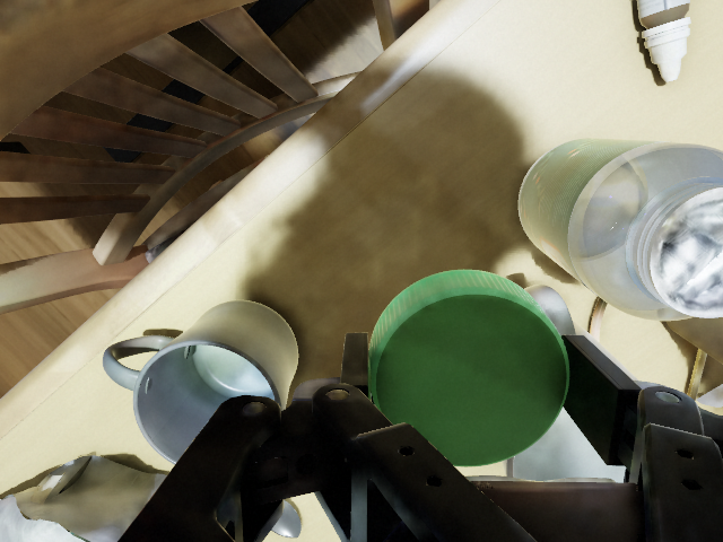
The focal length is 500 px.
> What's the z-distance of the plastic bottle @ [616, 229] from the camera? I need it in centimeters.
~20.8 cm
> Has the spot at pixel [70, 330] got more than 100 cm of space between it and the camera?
yes
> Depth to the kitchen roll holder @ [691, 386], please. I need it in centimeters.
~36.0 cm
